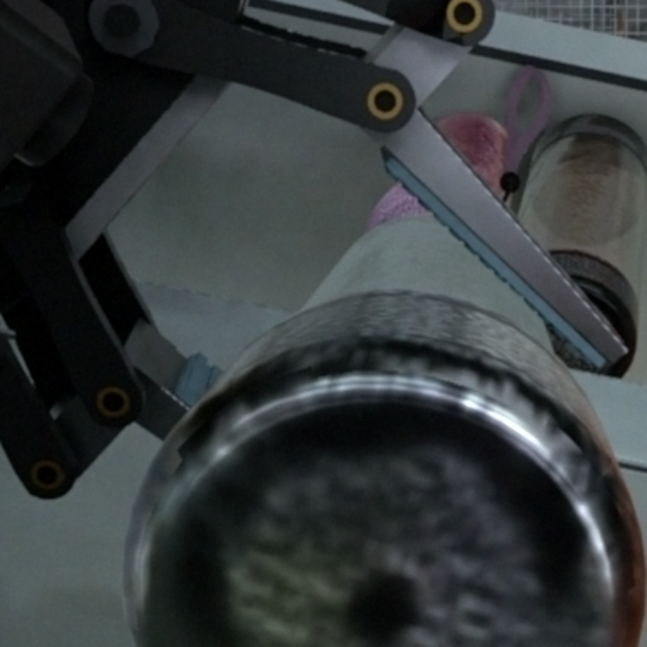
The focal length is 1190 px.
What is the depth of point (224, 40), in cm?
20.4
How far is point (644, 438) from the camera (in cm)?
40.4
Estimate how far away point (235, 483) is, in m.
0.134
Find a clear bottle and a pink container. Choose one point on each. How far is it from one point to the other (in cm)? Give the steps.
Clear bottle: at (574, 166), depth: about 65.7 cm
Pink container: at (484, 142), depth: about 69.2 cm
Gap across the image: about 5.3 cm
Depth gap = 69.2 - 65.7 = 3.5 cm
Straight-line distance = sqrt(gap across the image^2 + depth gap^2) = sqrt(5.3^2 + 3.5^2) = 6.4 cm
